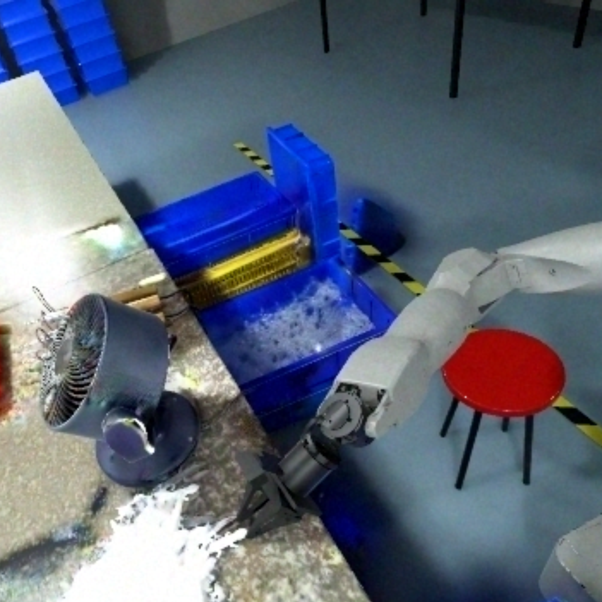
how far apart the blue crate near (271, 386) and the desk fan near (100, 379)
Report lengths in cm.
Just about 97.7 centimetres.
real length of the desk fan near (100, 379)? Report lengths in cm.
28.9 centimetres end to end.
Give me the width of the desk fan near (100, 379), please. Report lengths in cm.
roughly 18.2 centimetres
